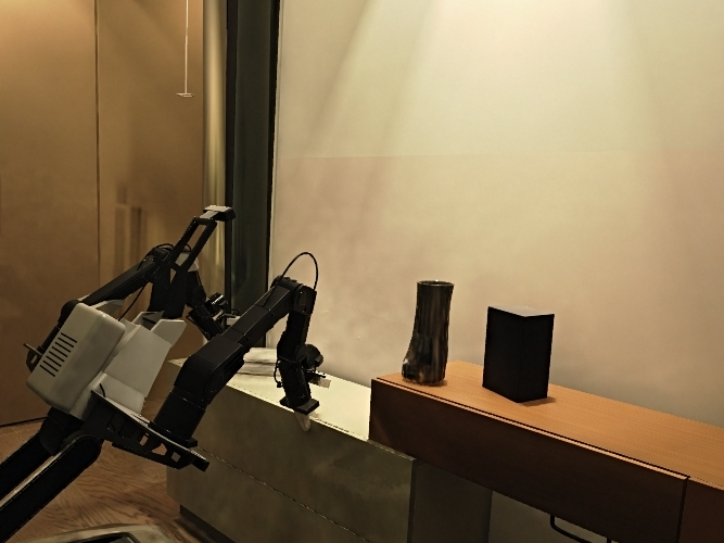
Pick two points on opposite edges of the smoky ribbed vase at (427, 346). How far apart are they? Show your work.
Real span ≈ 23.9 cm
Endpoints: (421, 383), (438, 281)
Span in the image = √((438 - 421)² + (383 - 281)²) = 103 px
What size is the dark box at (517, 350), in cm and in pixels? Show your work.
Real span ≈ 22.7 cm
Endpoints: (513, 401), (521, 305)
Span in the image = √((521 - 513)² + (401 - 305)²) = 96 px
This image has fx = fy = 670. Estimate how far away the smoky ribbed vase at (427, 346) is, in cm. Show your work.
Distance from the camera = focal length × real span / span in the image = 670 × 23.9 / 103 = 155.5 cm
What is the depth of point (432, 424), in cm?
146.6
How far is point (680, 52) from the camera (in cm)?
137.0
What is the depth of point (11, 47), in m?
2.949
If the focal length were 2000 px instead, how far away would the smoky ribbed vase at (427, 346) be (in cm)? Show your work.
Distance from the camera = focal length × real span / span in the image = 2000 × 23.9 / 103 = 464.1 cm
